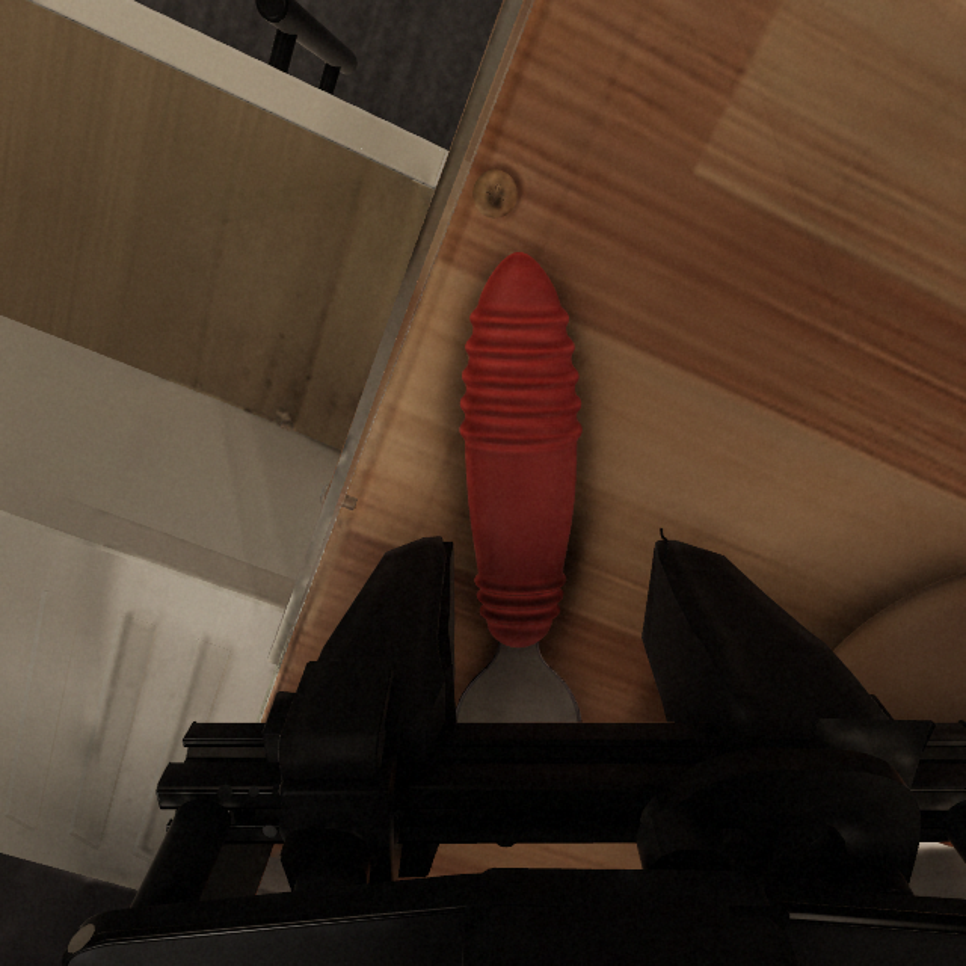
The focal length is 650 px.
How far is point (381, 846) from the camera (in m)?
0.072
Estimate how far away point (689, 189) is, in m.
0.111
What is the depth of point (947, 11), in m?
0.100
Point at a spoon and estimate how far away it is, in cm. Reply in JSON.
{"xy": [524, 353], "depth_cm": 11.3}
